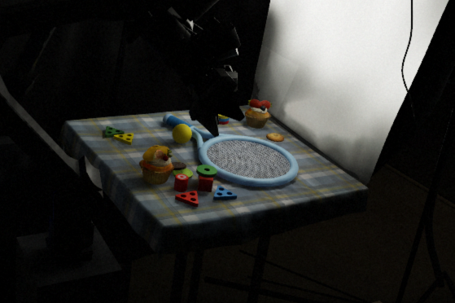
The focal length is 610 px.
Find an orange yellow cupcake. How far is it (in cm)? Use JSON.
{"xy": [154, 167], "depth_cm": 126.1}
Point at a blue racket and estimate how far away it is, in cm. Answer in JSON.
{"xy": [246, 182], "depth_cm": 131.4}
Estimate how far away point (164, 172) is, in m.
1.26
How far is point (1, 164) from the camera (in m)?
1.39
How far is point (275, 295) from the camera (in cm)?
201.3
